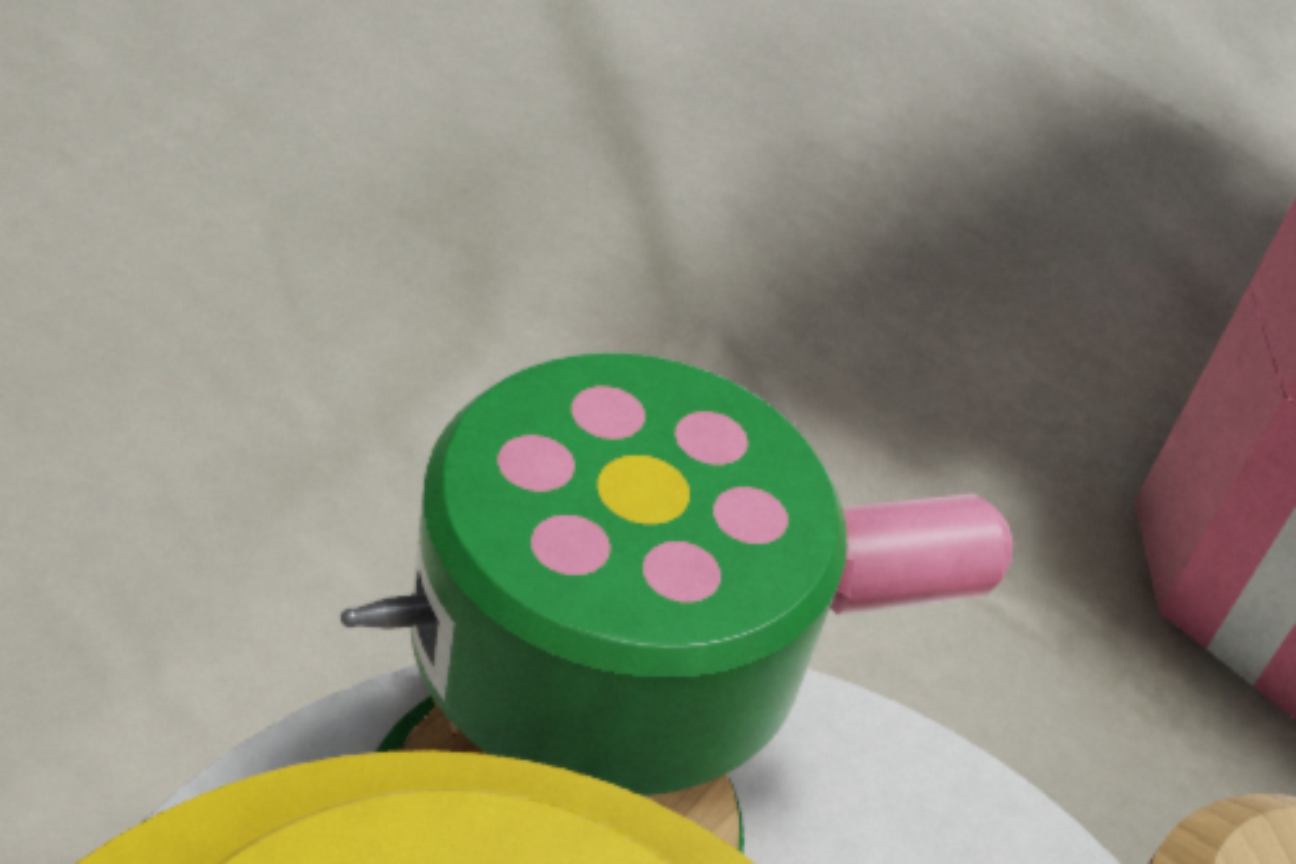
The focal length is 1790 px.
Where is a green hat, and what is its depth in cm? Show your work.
Location: (670, 597)
Endpoints: (422, 513), (824, 623)
Span in pixels = sqrt((824 - 422)**2 + (623 - 513)**2) = 417 px
Actual span ~ 4.8 cm
Distance from the camera = focal length * actual span / span in pixels = 1790 * 4.8 / 417 = 20.6 cm
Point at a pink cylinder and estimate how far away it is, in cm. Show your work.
Location: (958, 534)
Endpoints: (913, 499), (924, 603)
Span in pixels = sqrt((924 - 913)**2 + (603 - 499)**2) = 105 px
Actual span ~ 1.4 cm
Distance from the camera = focal length * actual span / span in pixels = 1790 * 1.4 / 105 = 23.9 cm
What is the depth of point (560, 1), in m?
0.56
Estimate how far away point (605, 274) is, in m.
0.48
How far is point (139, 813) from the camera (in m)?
0.35
